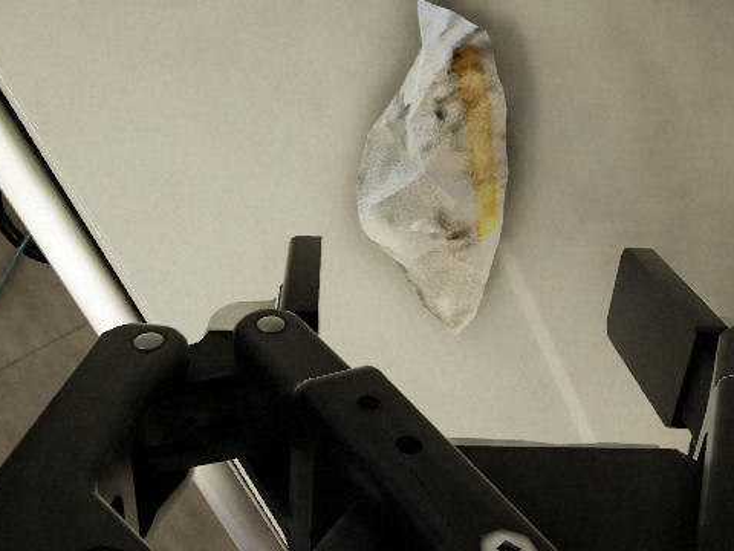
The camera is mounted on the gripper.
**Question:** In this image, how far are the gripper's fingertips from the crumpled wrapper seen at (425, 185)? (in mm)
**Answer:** about 33 millimetres

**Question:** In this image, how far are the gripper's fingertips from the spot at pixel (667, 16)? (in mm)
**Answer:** about 103 millimetres

